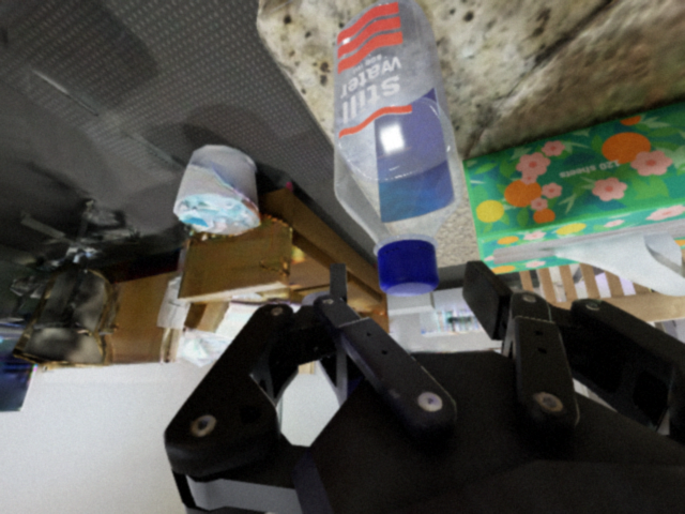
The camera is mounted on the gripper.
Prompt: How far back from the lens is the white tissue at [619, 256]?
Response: Roughly 11.6 in from the viewpoint.

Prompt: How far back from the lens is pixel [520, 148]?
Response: Roughly 12.2 in from the viewpoint.

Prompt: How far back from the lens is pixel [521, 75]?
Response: Roughly 9.9 in from the viewpoint.

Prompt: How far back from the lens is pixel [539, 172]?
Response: Roughly 11.6 in from the viewpoint.

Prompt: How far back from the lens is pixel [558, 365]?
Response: Roughly 3.1 in from the viewpoint.

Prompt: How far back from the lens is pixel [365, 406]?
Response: Roughly 3.1 in from the viewpoint.

